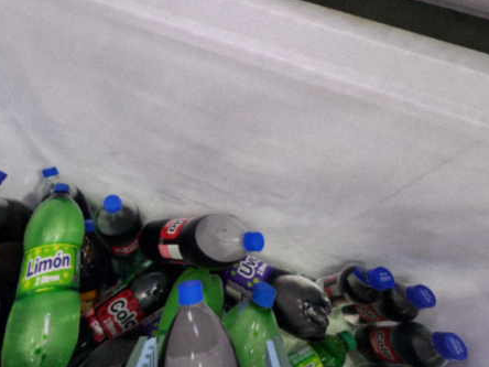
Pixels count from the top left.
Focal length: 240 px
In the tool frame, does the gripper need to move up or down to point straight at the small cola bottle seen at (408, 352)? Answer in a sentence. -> For pointing at the small cola bottle seen at (408, 352), the required vertical shift in the gripper frame is down.
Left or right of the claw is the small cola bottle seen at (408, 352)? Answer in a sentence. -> With the gripper as reference, the small cola bottle seen at (408, 352) sits to the right.
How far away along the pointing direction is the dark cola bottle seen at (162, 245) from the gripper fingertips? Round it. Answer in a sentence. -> The remaining forward travel before the fingers are even with the dark cola bottle seen at (162, 245) is 36 centimeters.
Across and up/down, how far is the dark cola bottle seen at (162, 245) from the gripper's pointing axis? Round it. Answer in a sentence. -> To line the gripper up with the dark cola bottle seen at (162, 245) in its own frame, it should move 11 centimeters left and 10 centimeters down.
